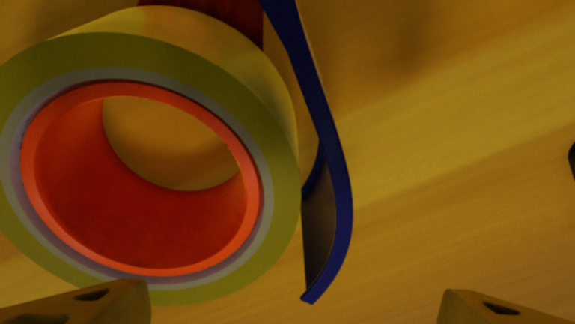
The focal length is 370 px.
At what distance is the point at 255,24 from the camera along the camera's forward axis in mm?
135

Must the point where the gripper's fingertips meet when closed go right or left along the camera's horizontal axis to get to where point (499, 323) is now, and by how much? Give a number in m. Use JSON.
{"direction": "right", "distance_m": 0.039}

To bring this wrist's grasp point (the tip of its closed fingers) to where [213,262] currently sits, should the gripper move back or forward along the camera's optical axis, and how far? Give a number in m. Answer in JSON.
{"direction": "forward", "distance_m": 0.038}

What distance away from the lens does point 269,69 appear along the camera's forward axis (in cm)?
13.1

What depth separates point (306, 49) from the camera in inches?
3.31

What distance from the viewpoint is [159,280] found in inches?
5.35

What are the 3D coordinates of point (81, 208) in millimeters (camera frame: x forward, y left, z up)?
(134, 74, -16)

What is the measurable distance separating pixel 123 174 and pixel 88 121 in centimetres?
2.9

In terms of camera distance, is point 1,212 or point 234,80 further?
point 1,212

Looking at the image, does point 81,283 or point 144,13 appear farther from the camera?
point 81,283

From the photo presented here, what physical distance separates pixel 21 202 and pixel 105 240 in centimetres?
2.9

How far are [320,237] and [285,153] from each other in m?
0.046

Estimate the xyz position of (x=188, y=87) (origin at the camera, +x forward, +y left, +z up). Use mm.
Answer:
(98, 26, 19)

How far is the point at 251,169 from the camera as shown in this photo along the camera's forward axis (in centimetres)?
11.3

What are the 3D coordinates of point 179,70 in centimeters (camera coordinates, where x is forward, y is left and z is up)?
(9.5, 2.8, 2.3)

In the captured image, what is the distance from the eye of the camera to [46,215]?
0.397ft

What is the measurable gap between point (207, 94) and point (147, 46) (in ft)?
0.060

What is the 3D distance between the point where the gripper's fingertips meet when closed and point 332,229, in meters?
0.040

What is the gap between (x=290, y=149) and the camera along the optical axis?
0.352 feet

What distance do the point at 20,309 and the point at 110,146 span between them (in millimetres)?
98

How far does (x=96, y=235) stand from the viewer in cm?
13.3

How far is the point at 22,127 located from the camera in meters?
0.106

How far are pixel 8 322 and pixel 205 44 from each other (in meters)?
0.076

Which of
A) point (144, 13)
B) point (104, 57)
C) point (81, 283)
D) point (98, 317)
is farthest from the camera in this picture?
point (81, 283)

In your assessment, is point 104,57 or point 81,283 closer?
point 104,57

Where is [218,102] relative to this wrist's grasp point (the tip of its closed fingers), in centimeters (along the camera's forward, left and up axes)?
(0.6, 2.0, 5.1)

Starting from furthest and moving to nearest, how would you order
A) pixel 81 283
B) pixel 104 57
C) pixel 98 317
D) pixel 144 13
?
pixel 81 283 → pixel 144 13 → pixel 104 57 → pixel 98 317
